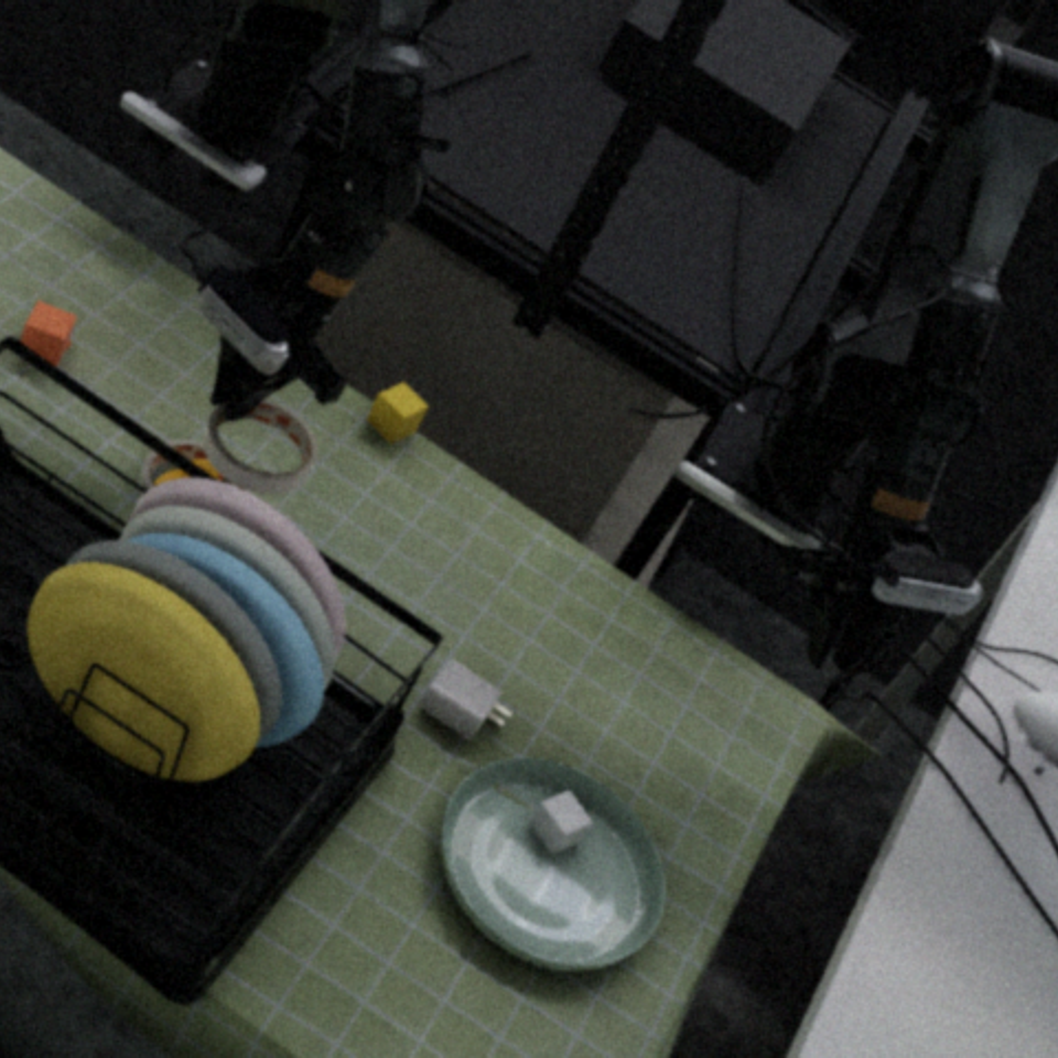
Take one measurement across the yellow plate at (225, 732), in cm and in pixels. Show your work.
Real size ≈ 17.7 cm
Opposite edges: (35, 597), (257, 739)
Apparent size = sqrt((257 - 35)^2 + (739 - 597)^2) = 264 px
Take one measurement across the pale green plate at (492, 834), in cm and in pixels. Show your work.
Real size ≈ 18.4 cm
Opposite edges: (465, 778), (636, 949)
Apparent size = sqrt((636 - 465)^2 + (949 - 778)^2) = 242 px
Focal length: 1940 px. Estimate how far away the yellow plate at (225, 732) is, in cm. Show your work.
Depth = focal length * real size / apparent size = 1940 * 17.7 / 264 = 130.1 cm
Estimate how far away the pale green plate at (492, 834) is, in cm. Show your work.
Depth = focal length * real size / apparent size = 1940 * 18.4 / 242 = 147.5 cm
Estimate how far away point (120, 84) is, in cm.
301.0
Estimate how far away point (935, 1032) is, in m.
1.42
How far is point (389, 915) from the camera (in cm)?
140.4
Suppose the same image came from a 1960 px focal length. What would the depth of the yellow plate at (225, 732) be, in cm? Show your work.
Depth = focal length * real size / apparent size = 1960 * 17.7 / 264 = 131.4 cm
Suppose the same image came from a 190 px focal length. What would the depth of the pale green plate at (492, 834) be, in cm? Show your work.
Depth = focal length * real size / apparent size = 190 * 18.4 / 242 = 14.4 cm
